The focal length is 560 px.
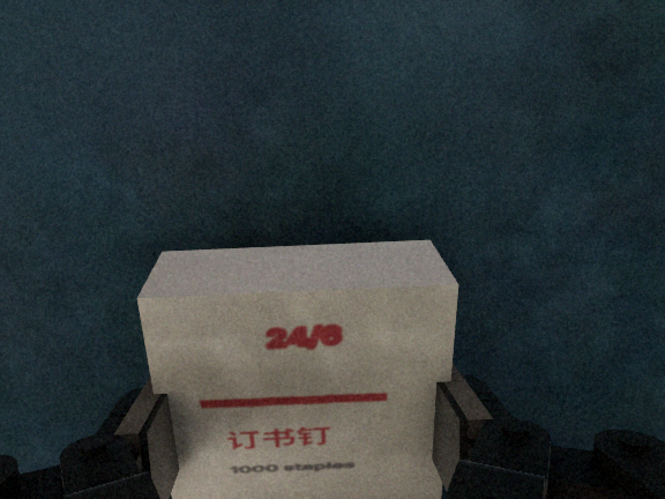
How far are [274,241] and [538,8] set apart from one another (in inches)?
3.79

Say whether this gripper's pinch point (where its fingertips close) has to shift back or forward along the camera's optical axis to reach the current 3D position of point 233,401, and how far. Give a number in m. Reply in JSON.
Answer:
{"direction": "back", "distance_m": 0.019}

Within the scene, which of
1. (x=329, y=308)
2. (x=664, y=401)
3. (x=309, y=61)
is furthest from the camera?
(x=664, y=401)

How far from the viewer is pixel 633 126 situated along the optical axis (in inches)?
6.59

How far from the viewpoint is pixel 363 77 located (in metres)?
0.15

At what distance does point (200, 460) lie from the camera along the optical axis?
0.443 ft

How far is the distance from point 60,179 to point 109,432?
7.9 cm

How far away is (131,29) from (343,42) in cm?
5.6

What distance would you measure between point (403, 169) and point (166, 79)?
7.1 cm

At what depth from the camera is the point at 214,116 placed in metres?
0.16

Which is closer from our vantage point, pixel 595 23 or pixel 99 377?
pixel 595 23

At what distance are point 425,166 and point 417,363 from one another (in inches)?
2.49

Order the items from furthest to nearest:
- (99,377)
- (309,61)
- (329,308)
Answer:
(99,377) > (309,61) > (329,308)

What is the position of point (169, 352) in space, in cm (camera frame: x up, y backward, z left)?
(-2.3, -12.3, 3.6)

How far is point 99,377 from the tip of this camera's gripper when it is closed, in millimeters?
80

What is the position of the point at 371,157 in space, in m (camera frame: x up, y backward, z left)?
(0.027, -0.164, -0.011)

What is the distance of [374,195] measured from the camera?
16.9cm

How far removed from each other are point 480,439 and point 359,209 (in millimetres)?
83

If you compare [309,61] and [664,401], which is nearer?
[309,61]

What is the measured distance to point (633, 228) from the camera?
7.08 inches

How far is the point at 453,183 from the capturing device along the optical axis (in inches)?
6.66

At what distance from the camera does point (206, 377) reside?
0.13 m

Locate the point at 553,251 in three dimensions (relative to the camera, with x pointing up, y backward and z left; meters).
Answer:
(-0.001, -0.181, -0.068)

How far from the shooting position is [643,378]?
0.664ft

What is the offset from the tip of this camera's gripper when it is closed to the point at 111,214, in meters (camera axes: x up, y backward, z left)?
(0.050, -0.016, 0.058)

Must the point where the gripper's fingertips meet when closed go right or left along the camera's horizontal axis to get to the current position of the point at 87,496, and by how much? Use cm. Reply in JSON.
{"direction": "left", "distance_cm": 2.8}
